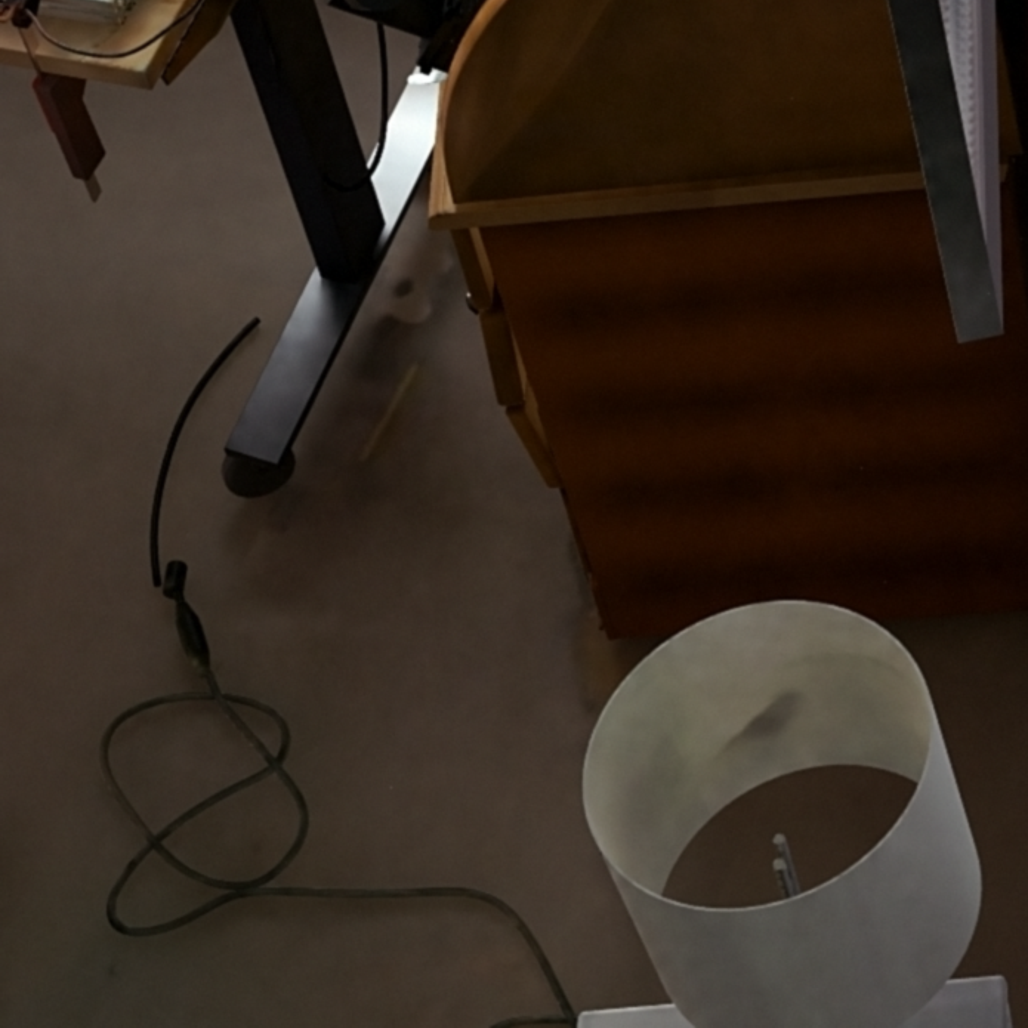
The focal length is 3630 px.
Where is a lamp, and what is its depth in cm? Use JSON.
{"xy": [883, 932], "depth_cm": 245.1}
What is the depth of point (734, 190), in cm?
347.9
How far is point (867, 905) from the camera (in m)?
2.41
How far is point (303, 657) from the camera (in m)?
4.20
